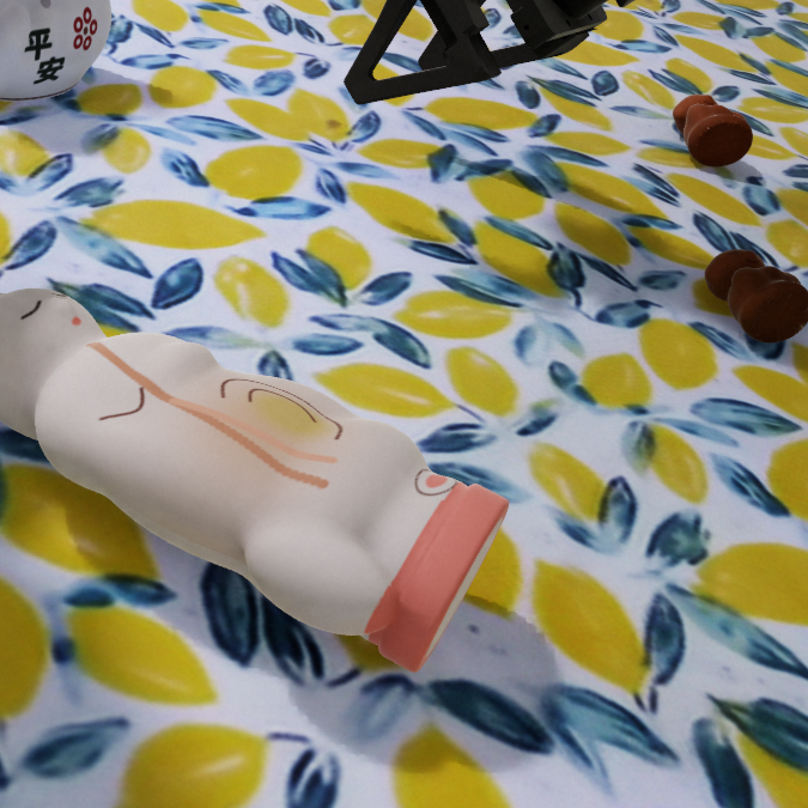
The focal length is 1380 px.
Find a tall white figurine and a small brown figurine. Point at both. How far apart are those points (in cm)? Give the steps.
Tall white figurine: pixel (144, 435), depth ≈ 44.3 cm
Small brown figurine: pixel (771, 291), depth ≈ 67.3 cm
Difference across the image ≈ 30.0 cm
Depth difference = 67.3 - 44.3 = 23.0 cm
Total distance = √(difference across the image² + depth difference²) = √(30.0² + 23.0²) = 37.8 cm
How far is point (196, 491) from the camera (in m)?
0.435
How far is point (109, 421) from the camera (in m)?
0.451
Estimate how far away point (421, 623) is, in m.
0.424
